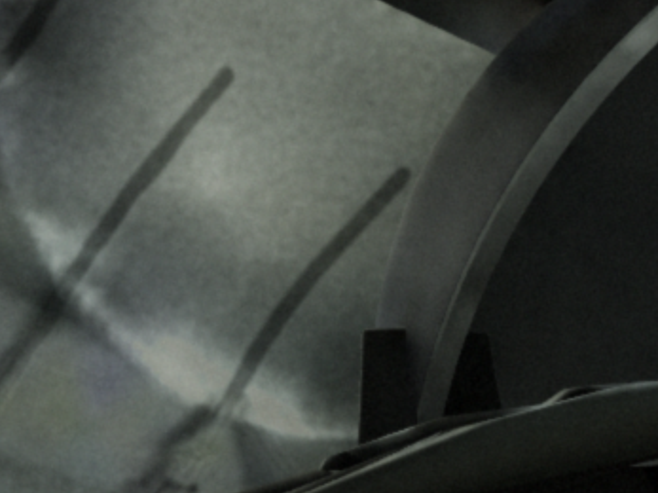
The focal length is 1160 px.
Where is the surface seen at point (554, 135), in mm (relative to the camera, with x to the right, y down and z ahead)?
(24, -12, 121)

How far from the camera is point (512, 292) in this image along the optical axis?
0.680 ft

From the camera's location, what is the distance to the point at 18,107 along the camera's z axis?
244 mm

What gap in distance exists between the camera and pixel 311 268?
0.833 feet

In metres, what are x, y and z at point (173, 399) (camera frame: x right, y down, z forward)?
(-0.034, 0.033, 0.257)

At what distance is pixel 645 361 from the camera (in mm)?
210

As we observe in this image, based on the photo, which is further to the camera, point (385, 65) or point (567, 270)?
point (385, 65)

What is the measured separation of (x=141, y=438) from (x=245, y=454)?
2.3 centimetres

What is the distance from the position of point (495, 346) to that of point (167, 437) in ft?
0.280

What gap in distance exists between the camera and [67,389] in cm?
25.6

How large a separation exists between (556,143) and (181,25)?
0.138m

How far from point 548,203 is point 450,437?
13.2cm

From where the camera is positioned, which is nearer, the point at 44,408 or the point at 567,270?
the point at 567,270

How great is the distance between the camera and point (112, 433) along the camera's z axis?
0.843 feet

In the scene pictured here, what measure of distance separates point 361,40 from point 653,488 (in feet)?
0.563

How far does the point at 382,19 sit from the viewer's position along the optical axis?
24.4cm

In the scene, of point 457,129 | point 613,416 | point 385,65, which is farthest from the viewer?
point 385,65

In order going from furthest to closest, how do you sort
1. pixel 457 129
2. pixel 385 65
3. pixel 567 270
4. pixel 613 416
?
pixel 385 65 → pixel 567 270 → pixel 457 129 → pixel 613 416

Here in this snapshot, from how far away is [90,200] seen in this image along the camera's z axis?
249 millimetres

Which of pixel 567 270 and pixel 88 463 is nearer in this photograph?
pixel 567 270

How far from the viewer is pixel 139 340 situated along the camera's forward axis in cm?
25.5

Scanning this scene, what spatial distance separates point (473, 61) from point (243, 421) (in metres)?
0.093

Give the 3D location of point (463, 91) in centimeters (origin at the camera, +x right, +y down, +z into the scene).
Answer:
(2.9, -3.3, 24.7)
